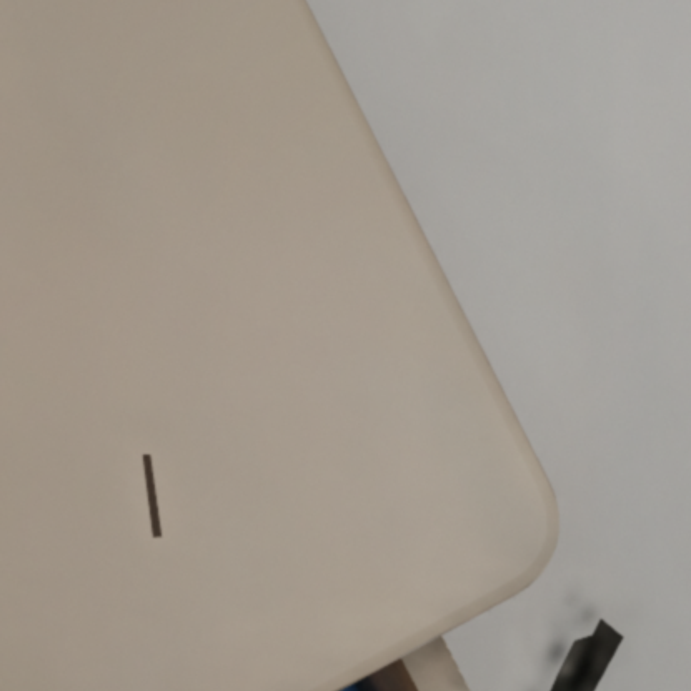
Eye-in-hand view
Estimate depth: the surface at (x=650, y=363). Measure in cm. Reply in plain English.

Roughly 27.5 cm from the viewpoint.

Is the surface at (x=383, y=20) farther from the camera than the surface at (x=413, y=561), or is it the other way around? Reply in plain English.

Farther: the surface at (x=383, y=20)

What's the distance to the surface at (x=150, y=110) from the camera position (cm)? Reply in plain English.

Somewhere near 14.2 cm.

What depth does the camera see the surface at (x=485, y=513) at (cm)? Reply in plain English.

I'd say 14.6 cm.

